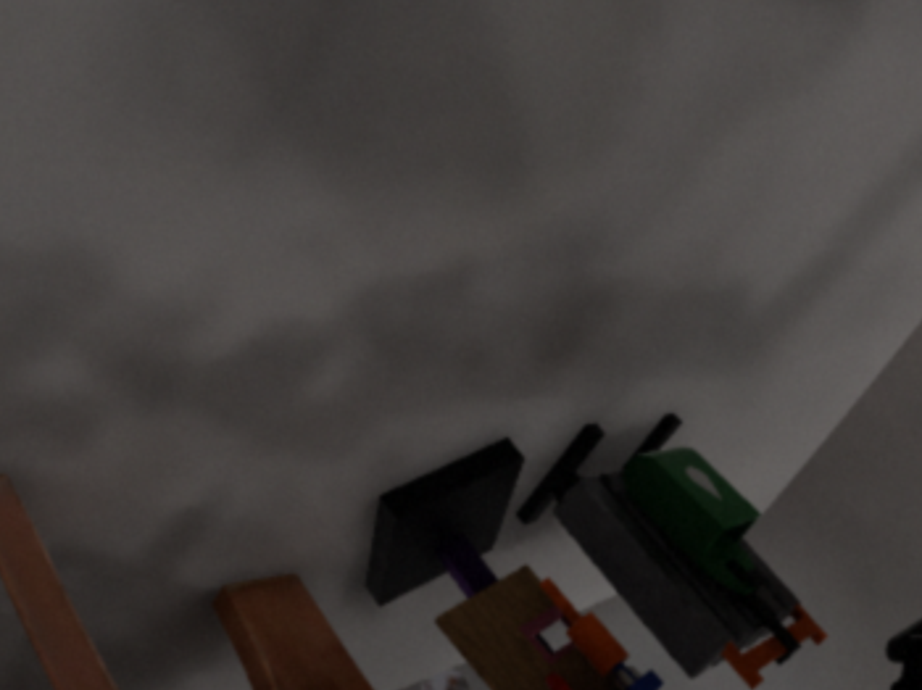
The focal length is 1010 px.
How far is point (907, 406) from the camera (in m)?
1.370
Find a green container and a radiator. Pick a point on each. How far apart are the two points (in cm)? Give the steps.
Green container: at (707, 506), depth ≈ 50.8 cm
Radiator: at (638, 575), depth ≈ 49.6 cm
Offset in the image plane ≈ 4.8 cm
Depth offset = 50.8 - 49.6 = 1.2 cm
Distance = √(offset in the image plane² + depth offset²) = √(4.8² + 1.2²) = 4.9 cm
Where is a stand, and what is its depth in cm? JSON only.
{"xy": [459, 517], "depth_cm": 46.1}
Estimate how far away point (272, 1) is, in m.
0.222
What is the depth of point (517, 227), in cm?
35.6
